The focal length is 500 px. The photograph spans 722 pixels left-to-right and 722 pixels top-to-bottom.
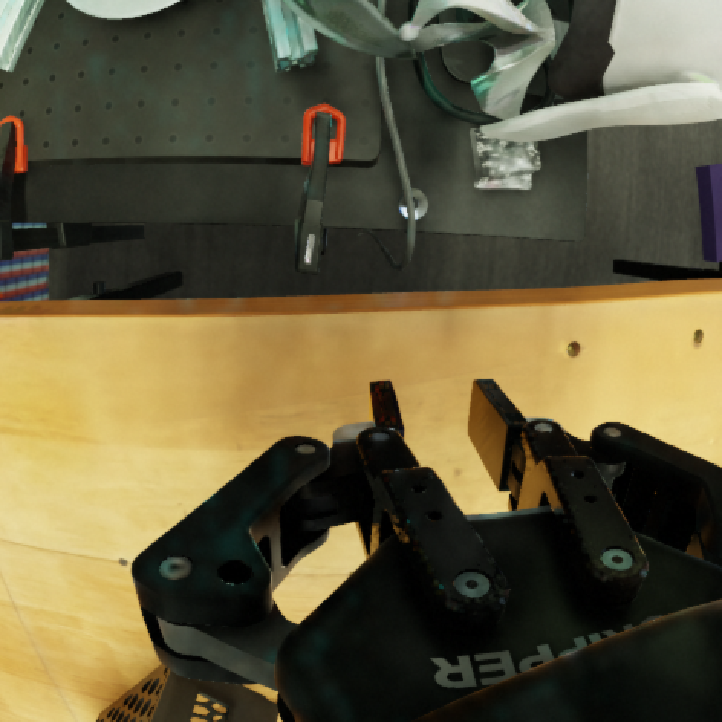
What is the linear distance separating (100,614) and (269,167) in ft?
1.03

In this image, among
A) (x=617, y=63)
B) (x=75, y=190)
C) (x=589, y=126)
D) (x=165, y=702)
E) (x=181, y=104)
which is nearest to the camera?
(x=617, y=63)

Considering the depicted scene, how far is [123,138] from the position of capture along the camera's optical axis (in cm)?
28.8

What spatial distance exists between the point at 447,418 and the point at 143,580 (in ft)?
0.58

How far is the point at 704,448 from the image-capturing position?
9.88 inches

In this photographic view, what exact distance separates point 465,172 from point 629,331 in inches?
6.23

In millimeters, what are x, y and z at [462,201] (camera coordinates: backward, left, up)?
(-323, -70, 106)

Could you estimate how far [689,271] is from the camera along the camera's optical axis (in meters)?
0.81

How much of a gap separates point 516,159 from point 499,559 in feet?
0.97

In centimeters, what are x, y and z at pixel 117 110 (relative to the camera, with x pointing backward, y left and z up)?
(-28.2, 16.6, 16.6)

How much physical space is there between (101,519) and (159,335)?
11.5 cm

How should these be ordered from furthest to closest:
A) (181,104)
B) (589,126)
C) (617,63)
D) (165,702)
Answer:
(181,104), (165,702), (589,126), (617,63)

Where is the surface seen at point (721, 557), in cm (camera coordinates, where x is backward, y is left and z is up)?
(-8.1, -7.4, -4.4)

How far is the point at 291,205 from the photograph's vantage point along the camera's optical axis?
0.32 meters

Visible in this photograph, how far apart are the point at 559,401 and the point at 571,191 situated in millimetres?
173

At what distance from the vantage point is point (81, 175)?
11.96 inches

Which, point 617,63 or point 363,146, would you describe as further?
point 363,146

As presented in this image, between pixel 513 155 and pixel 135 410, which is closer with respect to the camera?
pixel 135 410

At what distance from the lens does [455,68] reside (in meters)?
0.29

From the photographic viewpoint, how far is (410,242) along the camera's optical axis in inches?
12.39

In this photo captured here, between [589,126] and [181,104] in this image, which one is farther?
[181,104]

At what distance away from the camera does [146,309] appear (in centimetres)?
21.9

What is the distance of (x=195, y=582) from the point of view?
7.3 cm
